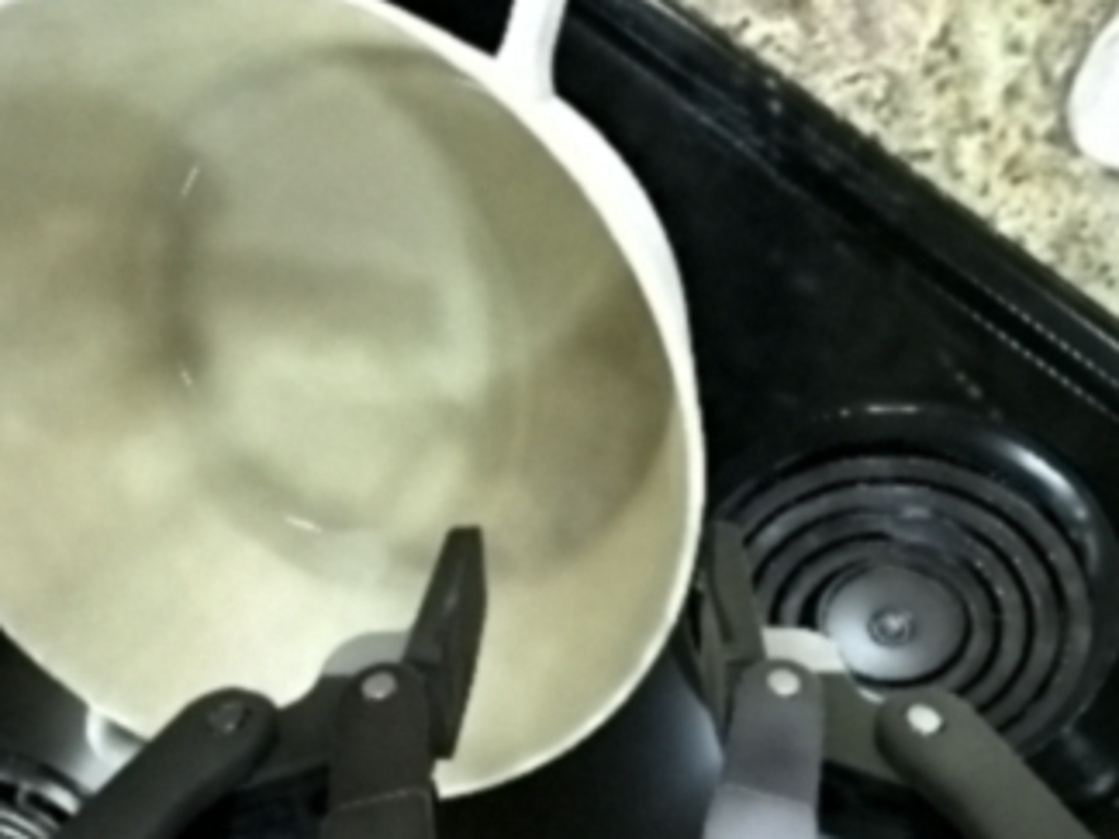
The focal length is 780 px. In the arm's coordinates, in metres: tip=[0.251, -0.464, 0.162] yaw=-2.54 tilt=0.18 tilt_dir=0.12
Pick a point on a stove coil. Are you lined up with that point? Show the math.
Stove coil: pixel (882, 630)
Going straight down, the gripper lands at: (668, 360)
Gap right in the image ~ 0.088 m
Gap up in the image ~ -0.116 m
Image right, in the arm's axes = (cos(yaw), sin(yaw)) = (cos(-2.54), sin(-2.54)) = (-0.824, -0.566)
Image up, in the arm's axes = (-sin(yaw), cos(yaw)) = (0.566, -0.824)
Move = gap right * image right + gap up * image up = 0.088 * (-0.824, -0.566) + (-0.116) * (0.566, -0.824) = (-0.138, 0.046) m
Target = tip + move = (0.251, -0.464) + (-0.138, 0.046) = (0.113, -0.418) m
Distance to move = sqrt((-0.138)**2 + 0.046**2) = 0.145 m
Lined up (within 0.02 m)? 0.145 >= 0.02, so no
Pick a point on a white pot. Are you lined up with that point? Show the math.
White pot: pixel (419, 315)
Going straight down, the gripper lands at: (668, 360)
Gap right in the image ~ -0.098 m
Gap up in the image ~ 0.011 m
Image right, in the arm's axes = (cos(yaw), sin(yaw)) = (cos(-2.54), sin(-2.54)) = (-0.824, -0.566)
Image up, in the arm's axes = (-sin(yaw), cos(yaw)) = (0.566, -0.824)
Move = gap right * image right + gap up * image up = -0.098 * (-0.824, -0.566) + 0.011 * (0.566, -0.824) = (0.087, 0.046) m
Target = tip + move = (0.251, -0.464) + (0.087, 0.046) = (0.338, -0.418) m
Distance to move = sqrt(0.087**2 + 0.046**2) = 0.098 m
Lined up (within 0.02 m)? 0.098 >= 0.02, so no
